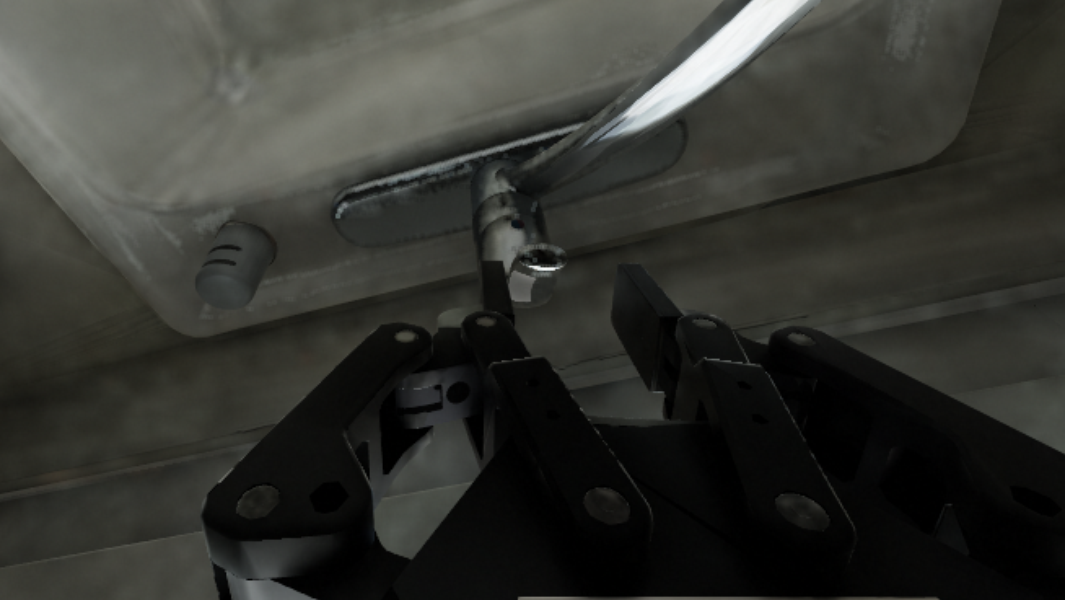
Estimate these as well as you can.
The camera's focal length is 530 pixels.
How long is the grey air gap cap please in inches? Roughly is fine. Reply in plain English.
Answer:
Estimated 3 inches.
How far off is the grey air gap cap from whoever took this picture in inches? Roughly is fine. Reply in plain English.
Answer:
Somewhere near 14 inches.
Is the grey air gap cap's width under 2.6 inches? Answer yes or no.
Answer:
Yes.
